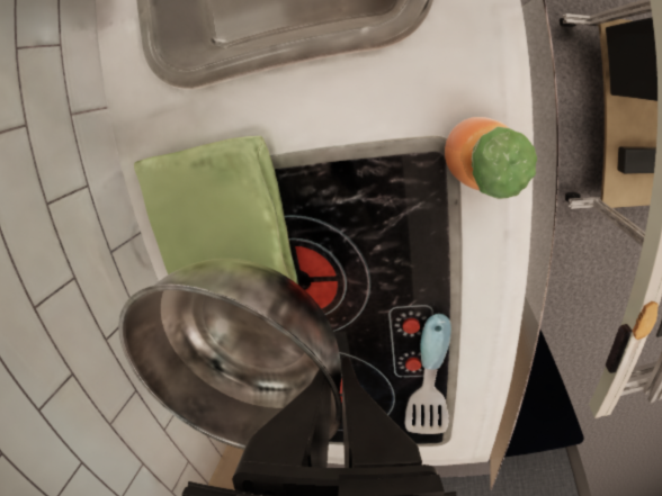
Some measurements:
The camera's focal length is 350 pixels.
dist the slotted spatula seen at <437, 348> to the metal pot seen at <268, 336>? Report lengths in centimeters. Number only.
11.0

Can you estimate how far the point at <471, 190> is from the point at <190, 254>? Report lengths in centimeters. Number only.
18.8

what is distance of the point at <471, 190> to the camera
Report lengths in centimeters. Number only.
18.2

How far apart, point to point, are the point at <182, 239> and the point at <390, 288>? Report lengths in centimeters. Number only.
14.4

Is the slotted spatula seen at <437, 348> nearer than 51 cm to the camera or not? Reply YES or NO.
YES

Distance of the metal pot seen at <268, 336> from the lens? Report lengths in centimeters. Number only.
19.5

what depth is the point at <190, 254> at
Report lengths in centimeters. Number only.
23.1

